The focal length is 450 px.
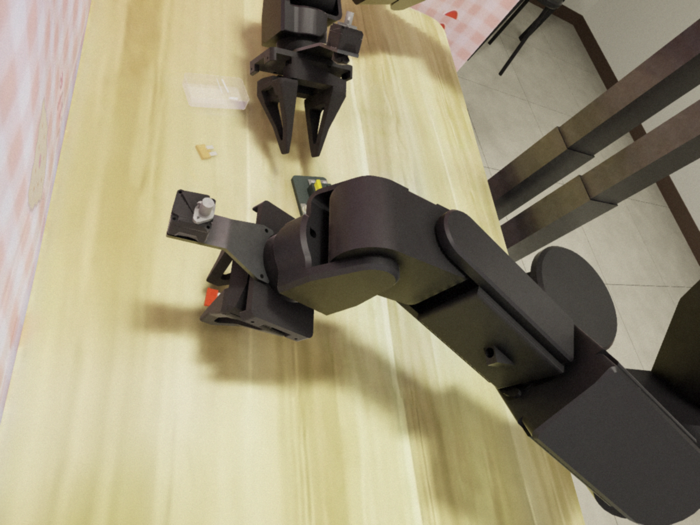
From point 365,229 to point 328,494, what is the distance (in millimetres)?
265

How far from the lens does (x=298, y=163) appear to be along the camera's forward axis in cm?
56.6

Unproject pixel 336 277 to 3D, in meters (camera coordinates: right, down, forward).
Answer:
(-0.009, 0.010, 0.295)

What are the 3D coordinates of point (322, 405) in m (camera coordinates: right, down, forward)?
(-0.027, 0.141, 0.444)

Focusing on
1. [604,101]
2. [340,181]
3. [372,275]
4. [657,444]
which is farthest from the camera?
[604,101]

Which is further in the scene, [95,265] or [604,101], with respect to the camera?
[604,101]

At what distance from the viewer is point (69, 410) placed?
13.48 inches

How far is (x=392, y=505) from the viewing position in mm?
436

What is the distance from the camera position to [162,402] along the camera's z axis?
0.376 metres

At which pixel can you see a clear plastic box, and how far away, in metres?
[194,85], 0.537 metres

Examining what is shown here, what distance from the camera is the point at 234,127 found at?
540 mm

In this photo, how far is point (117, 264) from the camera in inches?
15.95

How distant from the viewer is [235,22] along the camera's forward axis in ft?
2.034

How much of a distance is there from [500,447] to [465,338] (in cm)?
25.4

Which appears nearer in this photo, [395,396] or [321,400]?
[321,400]

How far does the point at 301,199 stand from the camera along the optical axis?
1.755 feet

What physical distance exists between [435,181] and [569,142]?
0.225 metres

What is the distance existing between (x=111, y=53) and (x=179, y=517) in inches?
18.60
